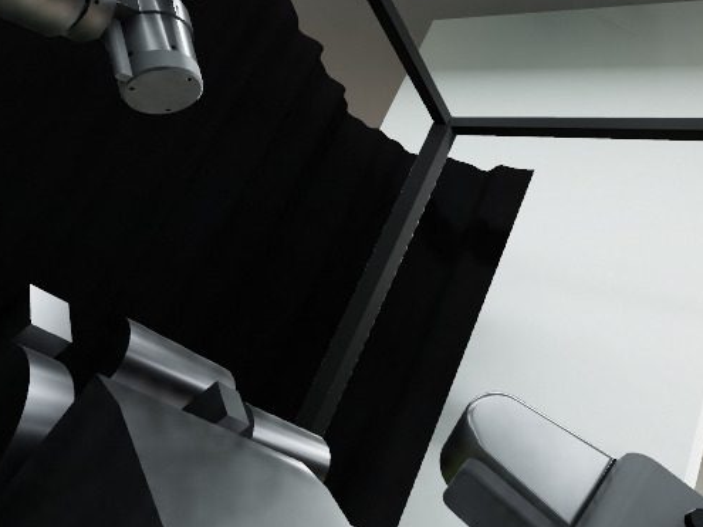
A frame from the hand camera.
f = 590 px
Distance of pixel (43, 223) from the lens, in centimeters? 118.7 cm
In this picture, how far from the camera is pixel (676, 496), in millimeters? 89 mm
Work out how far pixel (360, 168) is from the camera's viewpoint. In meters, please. 1.918 m
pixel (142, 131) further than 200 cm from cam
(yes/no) no
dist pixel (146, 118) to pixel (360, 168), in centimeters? 76.2 cm
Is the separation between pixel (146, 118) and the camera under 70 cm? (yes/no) no
